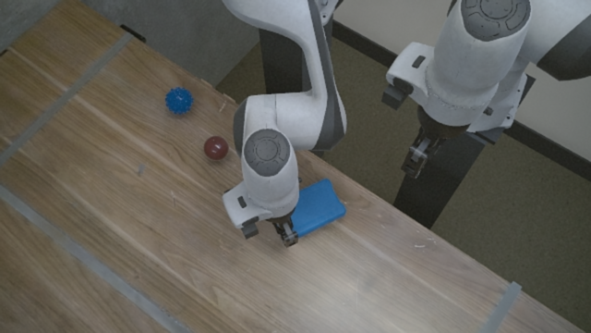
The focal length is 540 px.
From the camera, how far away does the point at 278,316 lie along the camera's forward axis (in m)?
1.046

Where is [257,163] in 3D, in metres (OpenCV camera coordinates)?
(-0.056, -0.005, 0.790)

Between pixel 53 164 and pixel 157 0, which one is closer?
pixel 53 164

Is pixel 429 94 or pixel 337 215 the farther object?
pixel 337 215

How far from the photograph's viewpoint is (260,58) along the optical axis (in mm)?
2362

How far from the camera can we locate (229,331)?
1036mm

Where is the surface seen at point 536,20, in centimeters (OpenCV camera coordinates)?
(26.6, -16.1, 59.9)

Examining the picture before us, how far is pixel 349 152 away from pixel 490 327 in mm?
1199

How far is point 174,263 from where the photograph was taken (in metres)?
1.094

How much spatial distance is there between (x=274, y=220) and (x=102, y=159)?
46.4cm

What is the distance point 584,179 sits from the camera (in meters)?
2.092

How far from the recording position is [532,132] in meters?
2.075

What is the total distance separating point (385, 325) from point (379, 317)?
1.8 centimetres

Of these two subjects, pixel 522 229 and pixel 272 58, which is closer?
pixel 272 58

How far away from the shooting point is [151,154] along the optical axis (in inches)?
47.18

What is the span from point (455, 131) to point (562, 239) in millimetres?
1525

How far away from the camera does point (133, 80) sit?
128.2 centimetres
